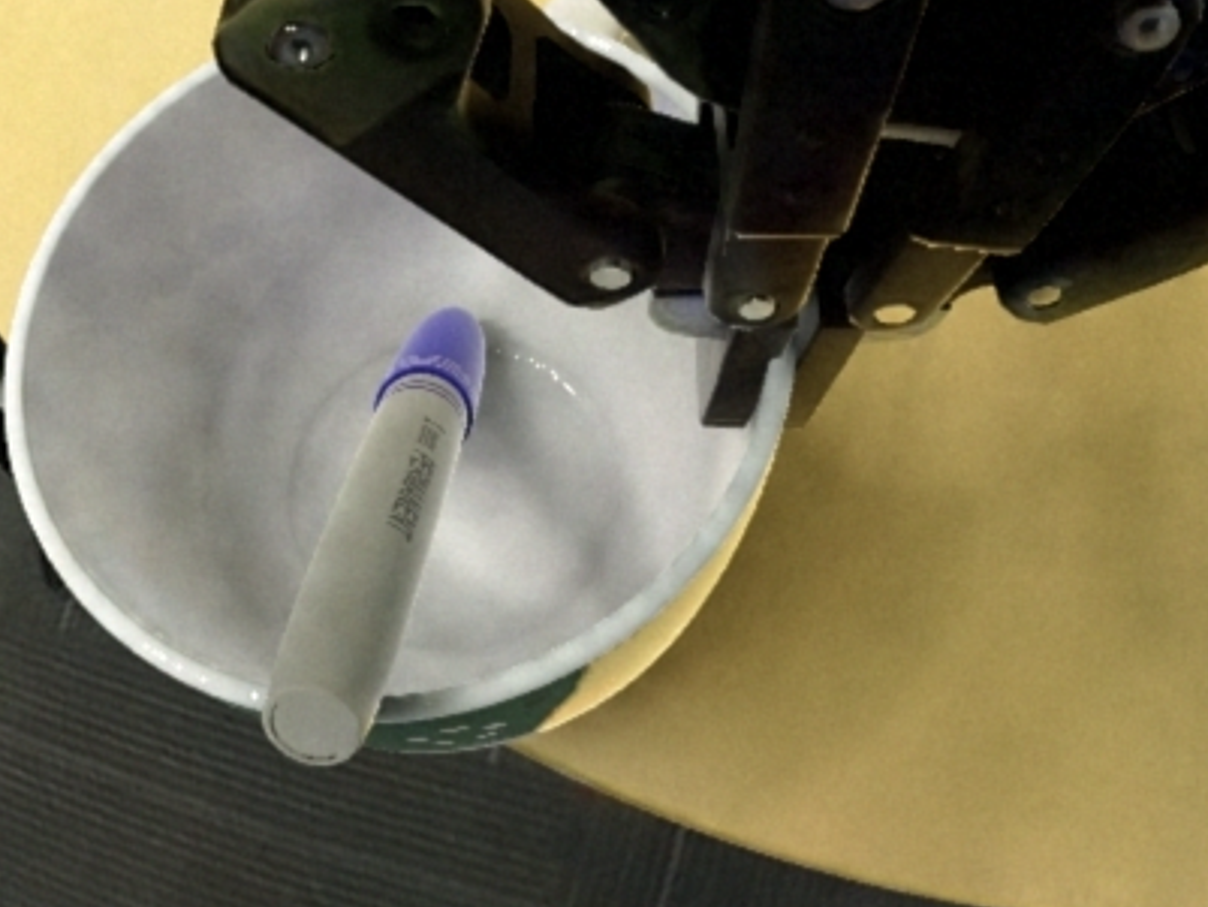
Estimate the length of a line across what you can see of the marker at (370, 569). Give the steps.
Actual size ≈ 1.4 cm
Opposite edges: (315, 551), (421, 586)
Size in pixels = √((421 - 315)² + (586 - 551)²) = 112 px
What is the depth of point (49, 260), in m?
0.163
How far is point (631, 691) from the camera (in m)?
0.225
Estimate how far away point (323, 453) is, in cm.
23.5
